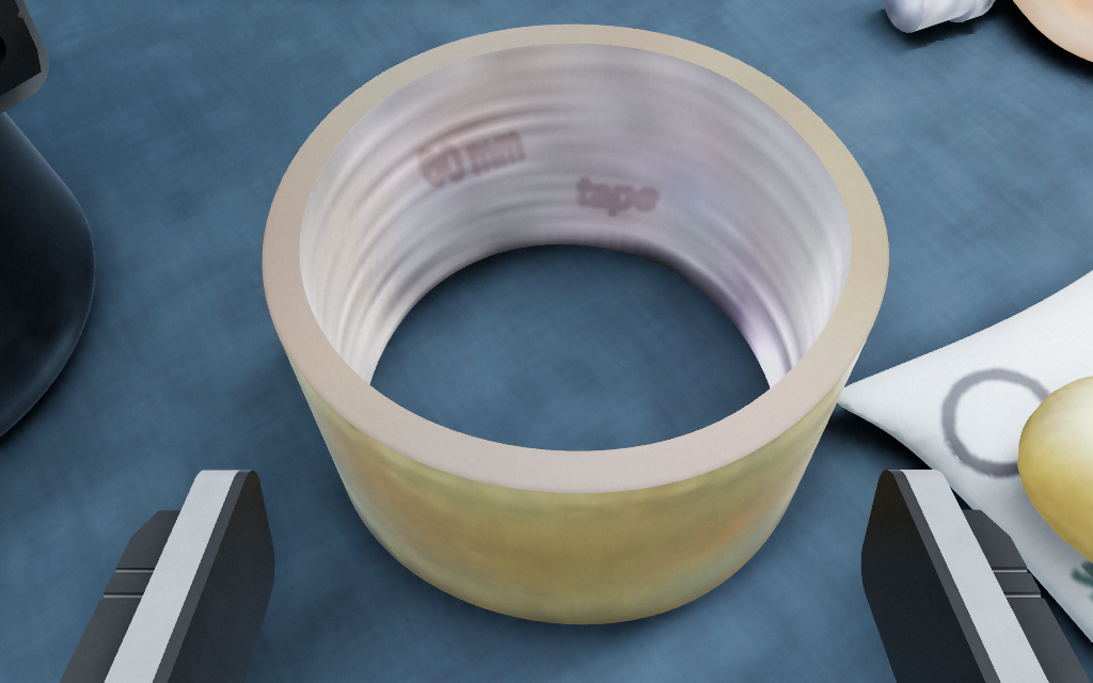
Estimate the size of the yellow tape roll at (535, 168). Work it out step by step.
Actual span ≈ 9.8 cm
Edges: (424, 580), (677, 37)
Apparent span = √((677 - 424)² + (580 - 37)²) = 599 px
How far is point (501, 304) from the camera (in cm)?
20.7
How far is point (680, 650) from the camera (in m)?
0.169
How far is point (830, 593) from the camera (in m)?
0.174
